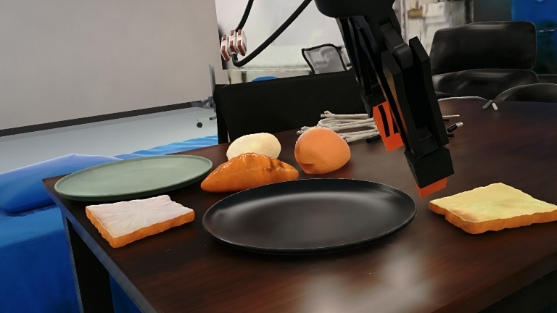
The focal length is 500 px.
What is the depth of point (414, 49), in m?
0.362
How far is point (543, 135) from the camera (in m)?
0.968
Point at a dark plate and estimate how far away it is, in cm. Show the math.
Pixel: (299, 211)
Endpoints: (202, 223), (417, 209)
Size in pixels = sqrt((417 - 202)**2 + (223 - 209)**2) = 215 px
Real size ~ 25.0 cm
Depth = focal length * real size / size in pixels = 500 * 25.0 / 215 = 58.1 cm
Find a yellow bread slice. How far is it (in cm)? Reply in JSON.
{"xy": [462, 212], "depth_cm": 56.1}
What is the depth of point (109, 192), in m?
0.811
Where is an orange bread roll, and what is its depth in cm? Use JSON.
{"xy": [315, 149], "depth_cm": 81.5}
